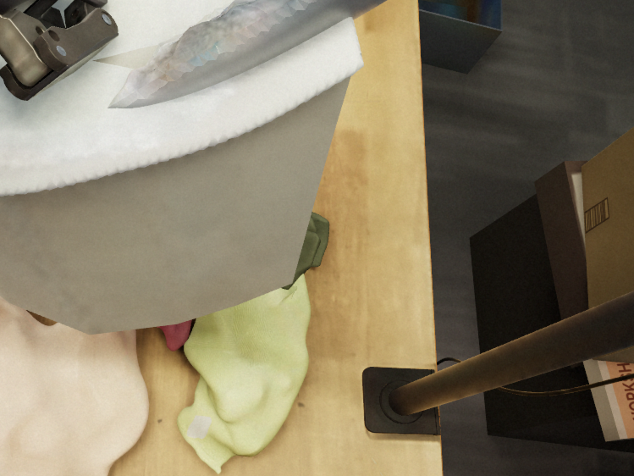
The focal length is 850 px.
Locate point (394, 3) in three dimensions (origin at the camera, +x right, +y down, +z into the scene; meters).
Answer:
(0.096, -0.289, 1.050)

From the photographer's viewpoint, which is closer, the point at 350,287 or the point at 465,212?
the point at 350,287

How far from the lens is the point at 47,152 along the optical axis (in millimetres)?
347

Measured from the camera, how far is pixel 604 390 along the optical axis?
131.1cm

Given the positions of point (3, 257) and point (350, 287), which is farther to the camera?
point (350, 287)

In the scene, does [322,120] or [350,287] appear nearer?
[322,120]

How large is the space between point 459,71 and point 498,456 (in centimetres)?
91.9

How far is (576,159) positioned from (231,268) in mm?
1714

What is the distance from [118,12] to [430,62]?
1.772m

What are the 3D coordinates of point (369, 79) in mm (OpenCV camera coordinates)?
(62, -189, 1009)

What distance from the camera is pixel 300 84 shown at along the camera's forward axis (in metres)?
0.346

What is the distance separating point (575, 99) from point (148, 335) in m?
1.601

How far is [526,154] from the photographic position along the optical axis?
2075 millimetres

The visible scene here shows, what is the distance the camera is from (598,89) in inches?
85.92

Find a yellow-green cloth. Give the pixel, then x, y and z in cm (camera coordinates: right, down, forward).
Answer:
(250,406), at (-6.2, 15.9, 79.9)

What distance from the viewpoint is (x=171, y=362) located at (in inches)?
33.70

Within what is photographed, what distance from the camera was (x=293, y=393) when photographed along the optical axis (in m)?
0.845

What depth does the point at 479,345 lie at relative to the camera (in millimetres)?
1893
